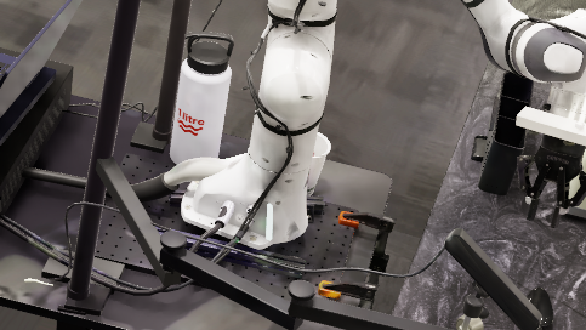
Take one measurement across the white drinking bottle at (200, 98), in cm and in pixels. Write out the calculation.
Real size ≈ 9.0 cm
Opposite edges: (177, 96), (226, 102)
Size in pixels = √((226 − 177)² + (102 − 96)²) = 49 px
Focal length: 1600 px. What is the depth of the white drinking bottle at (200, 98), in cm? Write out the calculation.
Distance = focal length × real size / size in pixels = 1600 × 9.0 / 49 = 293.9 cm
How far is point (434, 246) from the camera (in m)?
2.81
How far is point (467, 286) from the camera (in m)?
2.74
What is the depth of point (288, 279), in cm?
277.6
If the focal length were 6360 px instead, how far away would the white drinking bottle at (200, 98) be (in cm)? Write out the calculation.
Distance = focal length × real size / size in pixels = 6360 × 9.0 / 49 = 1168.2 cm
